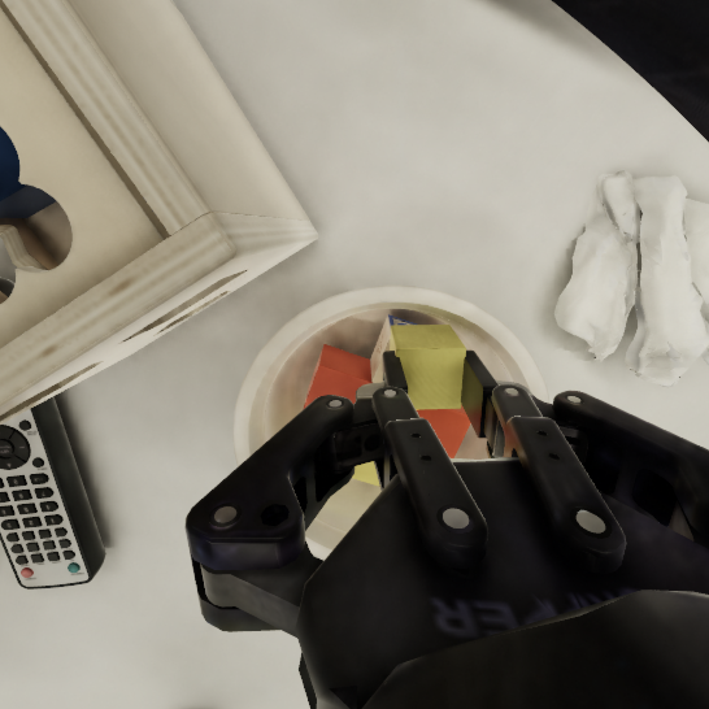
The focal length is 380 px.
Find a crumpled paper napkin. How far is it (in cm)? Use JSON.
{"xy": [704, 239], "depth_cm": 21.5}
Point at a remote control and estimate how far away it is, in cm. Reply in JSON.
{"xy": [51, 534], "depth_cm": 23.7}
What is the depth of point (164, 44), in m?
0.12
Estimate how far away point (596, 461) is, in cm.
12.2
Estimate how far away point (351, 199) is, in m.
0.21
